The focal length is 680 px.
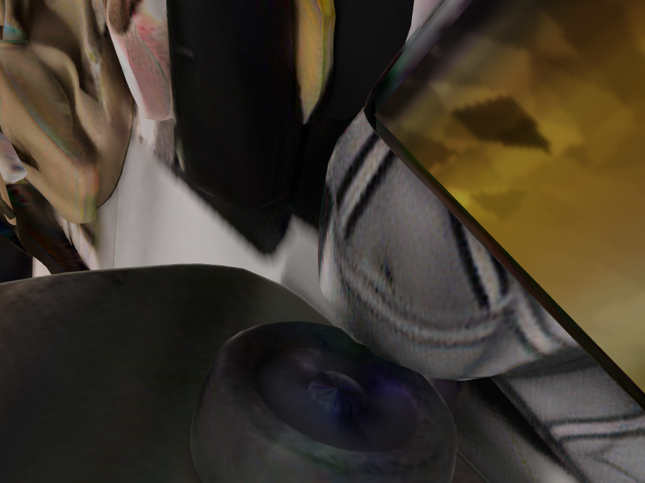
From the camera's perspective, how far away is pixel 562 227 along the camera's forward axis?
13.2 centimetres

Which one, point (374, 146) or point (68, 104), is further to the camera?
point (68, 104)

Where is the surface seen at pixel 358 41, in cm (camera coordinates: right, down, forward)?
(1.4, -7.5, 25.6)

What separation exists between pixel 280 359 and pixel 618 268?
108 millimetres

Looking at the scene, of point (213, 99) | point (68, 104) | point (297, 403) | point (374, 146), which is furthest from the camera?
point (68, 104)

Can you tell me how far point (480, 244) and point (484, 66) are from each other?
0.045m

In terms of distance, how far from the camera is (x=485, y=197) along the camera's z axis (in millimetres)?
138

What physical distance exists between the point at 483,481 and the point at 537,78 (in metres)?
0.158

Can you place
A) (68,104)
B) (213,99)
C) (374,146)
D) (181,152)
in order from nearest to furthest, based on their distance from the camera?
(374,146) → (213,99) → (181,152) → (68,104)

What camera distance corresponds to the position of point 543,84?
0.123 metres

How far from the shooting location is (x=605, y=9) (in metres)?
0.113

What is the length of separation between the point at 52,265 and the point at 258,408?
1.555ft

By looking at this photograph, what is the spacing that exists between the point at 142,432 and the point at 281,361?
0.048 meters

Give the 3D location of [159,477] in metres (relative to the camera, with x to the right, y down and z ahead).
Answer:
(-0.047, 0.068, 0.195)

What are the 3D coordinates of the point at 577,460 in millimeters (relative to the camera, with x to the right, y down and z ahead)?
(74, 63, 197)

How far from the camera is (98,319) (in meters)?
0.245

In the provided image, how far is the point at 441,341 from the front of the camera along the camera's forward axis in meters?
0.166

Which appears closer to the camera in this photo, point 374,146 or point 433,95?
point 433,95

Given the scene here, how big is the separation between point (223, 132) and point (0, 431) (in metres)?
0.167

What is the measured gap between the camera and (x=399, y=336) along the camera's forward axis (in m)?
0.173

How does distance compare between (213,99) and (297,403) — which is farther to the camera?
(213,99)

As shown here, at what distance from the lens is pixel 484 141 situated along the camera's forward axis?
0.438ft

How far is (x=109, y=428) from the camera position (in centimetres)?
20.5
